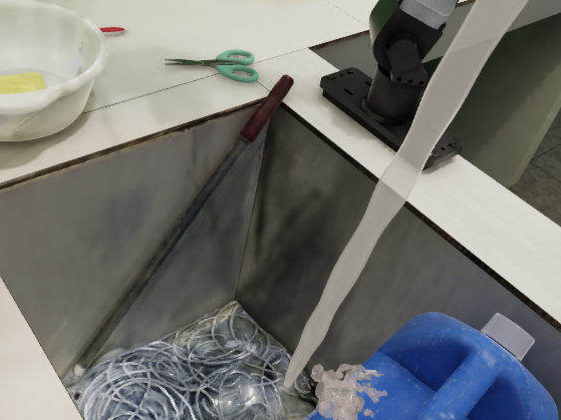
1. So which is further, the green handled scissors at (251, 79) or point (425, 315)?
the green handled scissors at (251, 79)
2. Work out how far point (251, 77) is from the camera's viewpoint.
80 cm
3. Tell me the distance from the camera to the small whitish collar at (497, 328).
53 cm
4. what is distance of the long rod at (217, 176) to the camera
78 cm
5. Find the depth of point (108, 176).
68 cm
